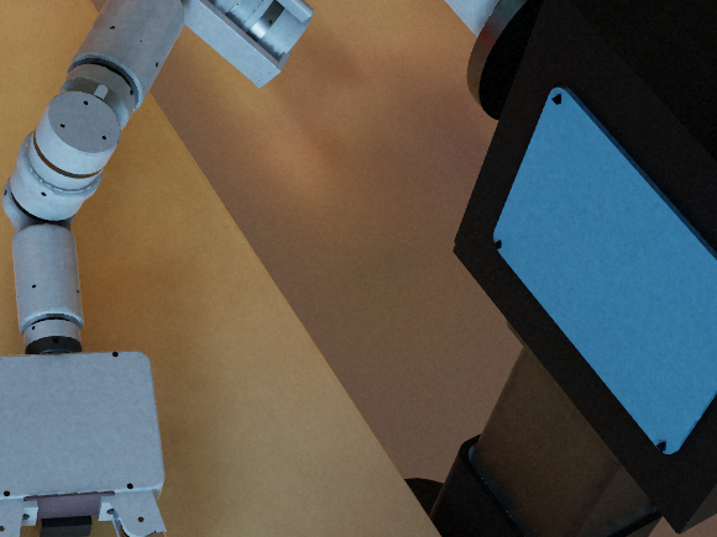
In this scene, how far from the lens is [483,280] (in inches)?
47.88

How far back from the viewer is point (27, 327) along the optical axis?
131.1cm

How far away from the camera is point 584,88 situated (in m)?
1.03

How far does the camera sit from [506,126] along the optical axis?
1.12m

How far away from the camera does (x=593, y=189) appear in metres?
1.05

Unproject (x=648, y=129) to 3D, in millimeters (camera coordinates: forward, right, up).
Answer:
(991, 179, 86)

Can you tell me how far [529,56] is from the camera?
1.07 m

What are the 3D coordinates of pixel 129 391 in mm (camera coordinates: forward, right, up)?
(1277, -187, -101)

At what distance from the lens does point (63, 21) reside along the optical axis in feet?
5.45

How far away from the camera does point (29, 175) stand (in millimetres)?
1311

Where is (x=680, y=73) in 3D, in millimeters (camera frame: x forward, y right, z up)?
(990, 198, 120)

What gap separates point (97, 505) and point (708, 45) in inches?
23.03

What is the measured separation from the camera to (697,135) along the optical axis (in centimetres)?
96.0
